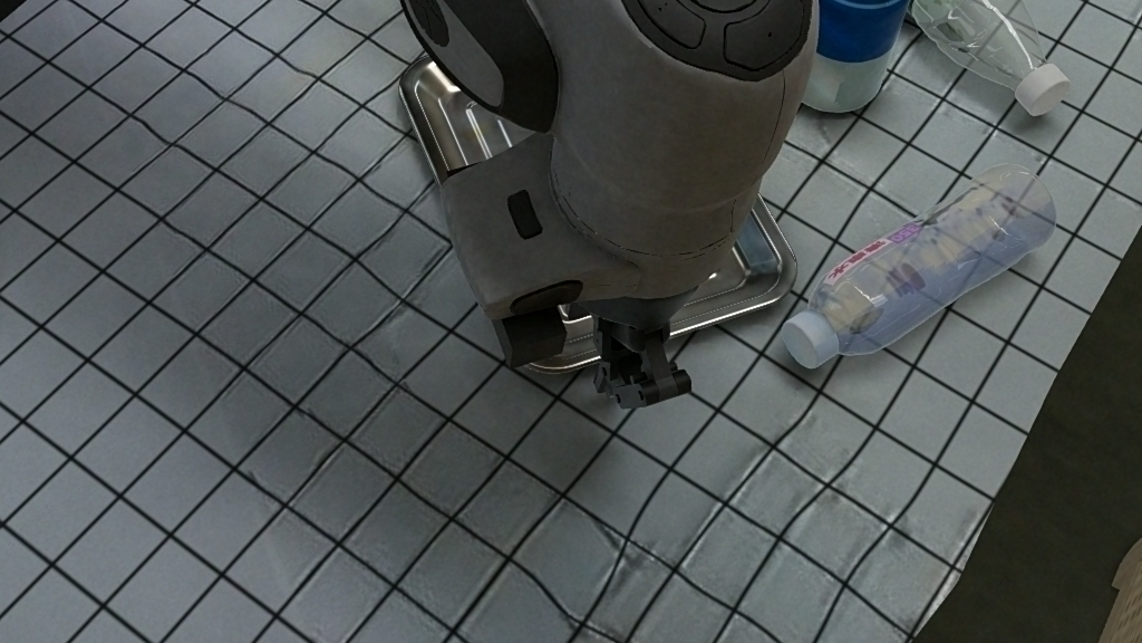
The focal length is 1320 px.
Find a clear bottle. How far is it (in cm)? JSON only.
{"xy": [1003, 228], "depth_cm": 77.2}
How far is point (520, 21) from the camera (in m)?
0.47
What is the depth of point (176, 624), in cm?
68.8
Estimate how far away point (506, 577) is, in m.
0.71
